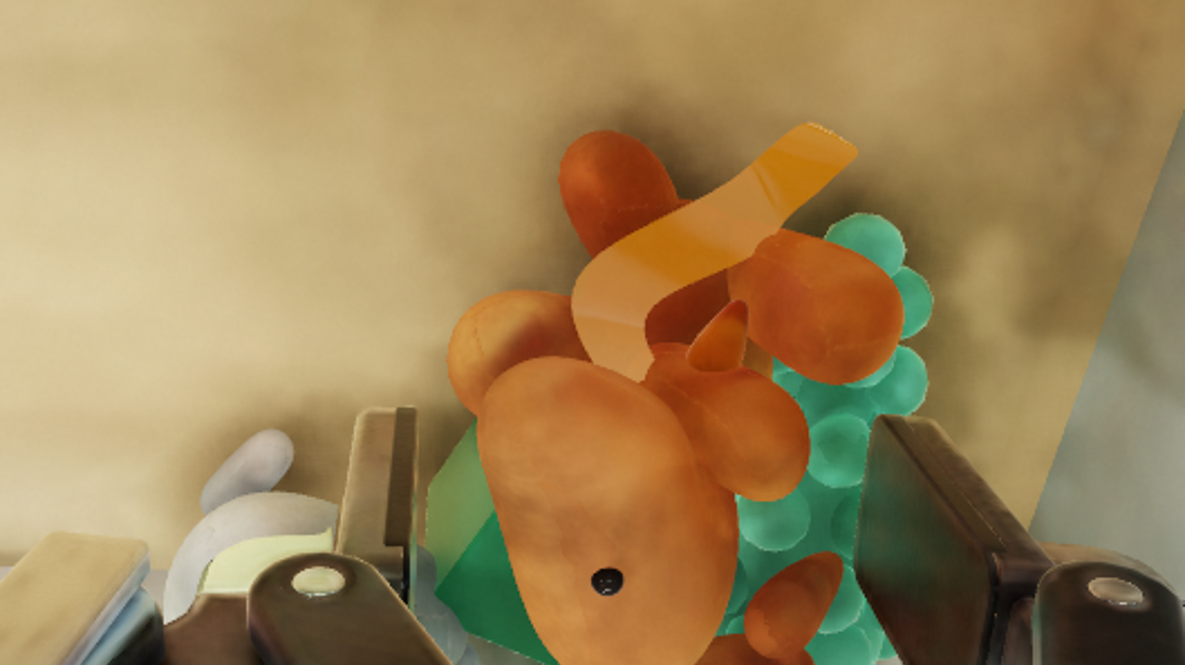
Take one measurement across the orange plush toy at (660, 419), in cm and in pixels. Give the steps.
Physical span ≈ 4.4 cm
Opposite edges: (448, 368), (810, 456)
Span in the image = sqrt((810 - 448)^2 + (456 - 368)^2) = 373 px
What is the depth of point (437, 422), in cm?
22.0
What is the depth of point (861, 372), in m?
0.163
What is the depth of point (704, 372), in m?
0.160
